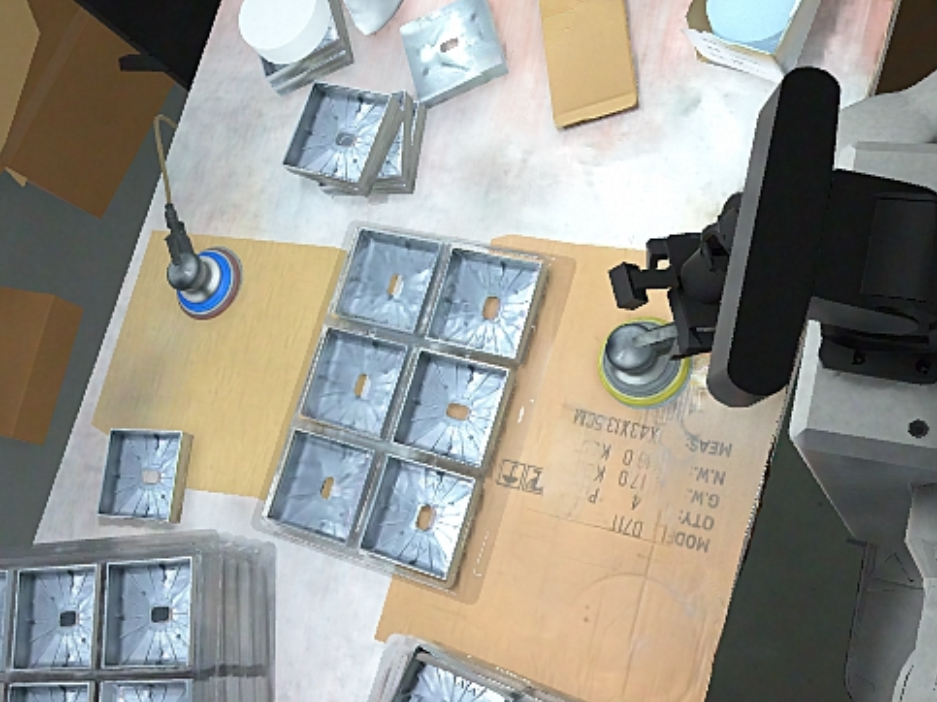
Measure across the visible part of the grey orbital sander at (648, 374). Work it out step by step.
Actual span: about 11.8 cm
Edges: (622, 322), (664, 405)
Apparent span = sqrt((664 - 622)^2 + (405 - 322)^2) = 93 px
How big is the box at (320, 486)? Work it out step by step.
Actual span: about 13.4 cm
Edges: (306, 532), (336, 438)
Apparent span = sqrt((336 - 306)^2 + (532 - 438)^2) = 99 px
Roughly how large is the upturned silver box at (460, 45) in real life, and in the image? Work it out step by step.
Actual span: about 13.6 cm
Edges: (409, 69), (496, 30)
Apparent span = sqrt((496 - 409)^2 + (69 - 30)^2) = 95 px
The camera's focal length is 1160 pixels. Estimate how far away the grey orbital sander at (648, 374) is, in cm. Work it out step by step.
Distance = focal length * actual span / apparent span = 1160 * 11.8 / 93 = 147.2 cm
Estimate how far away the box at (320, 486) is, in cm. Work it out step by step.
Distance = focal length * actual span / apparent span = 1160 * 13.4 / 99 = 157.0 cm
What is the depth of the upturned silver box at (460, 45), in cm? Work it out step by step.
Distance = focal length * actual span / apparent span = 1160 * 13.6 / 95 = 166.1 cm
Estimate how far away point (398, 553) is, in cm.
150.1
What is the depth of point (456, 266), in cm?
157.3
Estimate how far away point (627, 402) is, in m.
1.429
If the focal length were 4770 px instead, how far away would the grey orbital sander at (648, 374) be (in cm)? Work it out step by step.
Distance = focal length * actual span / apparent span = 4770 * 11.8 / 93 = 605.2 cm
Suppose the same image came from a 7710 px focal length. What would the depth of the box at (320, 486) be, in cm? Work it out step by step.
Distance = focal length * actual span / apparent span = 7710 * 13.4 / 99 = 1043.6 cm
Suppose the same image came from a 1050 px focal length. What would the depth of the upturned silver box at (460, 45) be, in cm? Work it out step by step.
Distance = focal length * actual span / apparent span = 1050 * 13.6 / 95 = 150.3 cm
